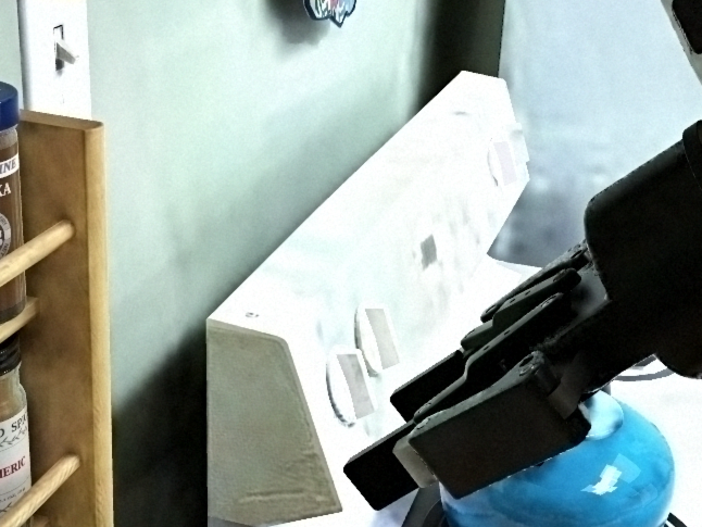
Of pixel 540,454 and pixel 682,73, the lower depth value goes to pixel 540,454.
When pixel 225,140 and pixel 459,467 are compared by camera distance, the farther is pixel 225,140.
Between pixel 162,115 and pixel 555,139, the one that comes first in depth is pixel 162,115.
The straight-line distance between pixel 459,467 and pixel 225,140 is 624 mm.
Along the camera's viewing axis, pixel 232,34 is 946 mm out.
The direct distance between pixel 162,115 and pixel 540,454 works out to 545 mm.
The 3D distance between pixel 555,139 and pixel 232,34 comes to 676 mm.
